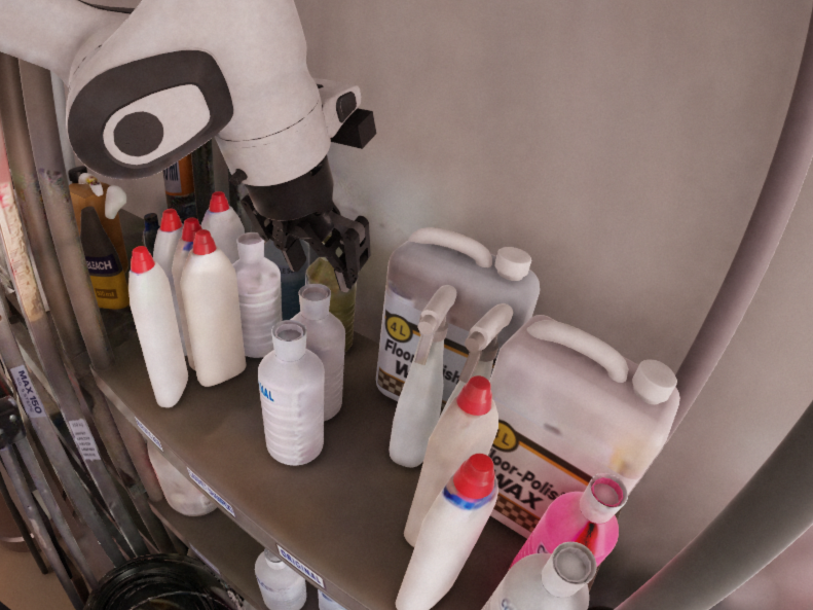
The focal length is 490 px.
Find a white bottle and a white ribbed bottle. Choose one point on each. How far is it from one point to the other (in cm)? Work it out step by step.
White bottle: at (159, 338), depth ≈ 66.2 cm
White ribbed bottle: at (296, 444), depth ≈ 64.2 cm
Offset across the image ≈ 24.8 cm
Depth offset = 66.2 − 64.2 = 2.0 cm
Straight-line distance = √(offset across the image² + depth offset²) = √(24.8² + 2.0²) = 24.9 cm
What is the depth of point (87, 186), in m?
0.867
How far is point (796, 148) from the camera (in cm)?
33.0
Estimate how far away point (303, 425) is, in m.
0.622
